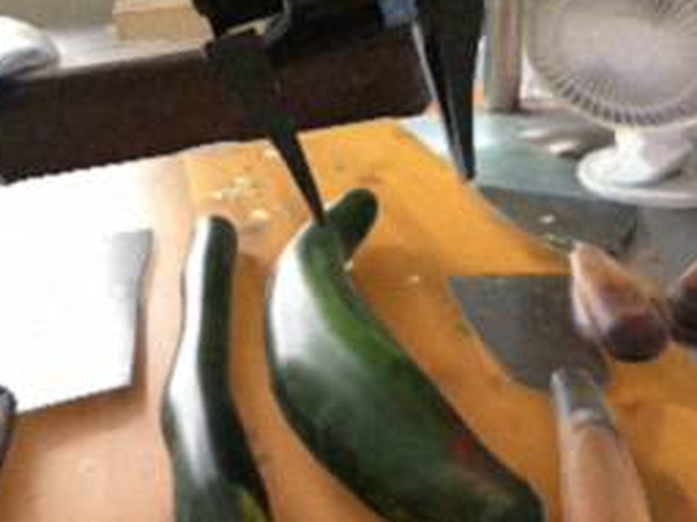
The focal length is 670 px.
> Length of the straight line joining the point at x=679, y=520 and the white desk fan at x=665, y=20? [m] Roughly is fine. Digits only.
0.31
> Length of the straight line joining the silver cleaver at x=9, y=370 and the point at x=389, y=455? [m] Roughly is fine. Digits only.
0.20
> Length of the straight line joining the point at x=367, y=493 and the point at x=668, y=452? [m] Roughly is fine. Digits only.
0.12
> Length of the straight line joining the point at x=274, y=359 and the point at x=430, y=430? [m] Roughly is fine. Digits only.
0.08
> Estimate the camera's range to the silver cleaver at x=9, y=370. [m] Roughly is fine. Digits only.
0.31
